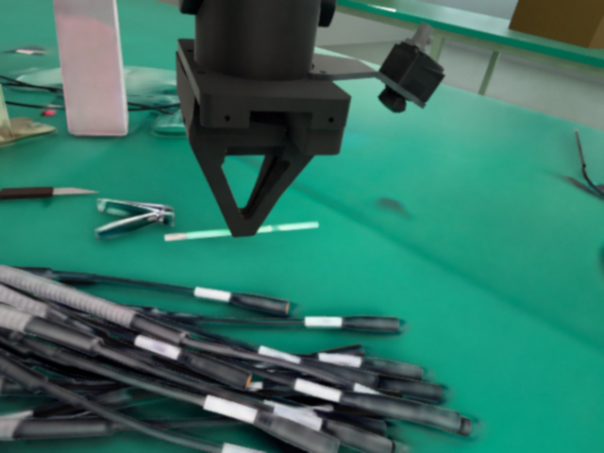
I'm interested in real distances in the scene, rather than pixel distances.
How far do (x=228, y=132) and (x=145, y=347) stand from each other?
10.6 cm

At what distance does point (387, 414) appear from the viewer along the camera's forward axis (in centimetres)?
18.6

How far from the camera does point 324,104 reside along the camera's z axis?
0.585ft

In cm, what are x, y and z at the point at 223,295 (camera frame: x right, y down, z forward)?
(-4.5, 4.0, 24.4)

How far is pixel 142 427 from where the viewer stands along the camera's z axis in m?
0.166

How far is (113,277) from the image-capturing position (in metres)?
0.241

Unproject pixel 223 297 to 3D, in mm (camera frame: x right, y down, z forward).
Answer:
(-45, 41, 244)

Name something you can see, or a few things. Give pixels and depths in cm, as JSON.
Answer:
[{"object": "pale green stick", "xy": [218, 232], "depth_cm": 25.7}, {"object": "small craft knife", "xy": [23, 192], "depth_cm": 30.3}, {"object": "pink plastic bottle", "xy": [96, 63], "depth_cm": 37.9}]

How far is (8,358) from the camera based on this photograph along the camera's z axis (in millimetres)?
179

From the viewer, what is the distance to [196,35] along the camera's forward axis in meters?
0.192

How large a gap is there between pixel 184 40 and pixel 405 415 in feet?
0.725

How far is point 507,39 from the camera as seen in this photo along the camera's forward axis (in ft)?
5.838

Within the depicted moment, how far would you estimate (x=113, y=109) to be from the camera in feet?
1.320

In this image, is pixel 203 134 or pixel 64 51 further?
pixel 64 51

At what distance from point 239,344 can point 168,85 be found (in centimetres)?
45.8

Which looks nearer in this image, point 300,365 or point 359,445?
point 359,445

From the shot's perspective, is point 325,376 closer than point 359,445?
No

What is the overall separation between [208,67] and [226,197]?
2.79 inches
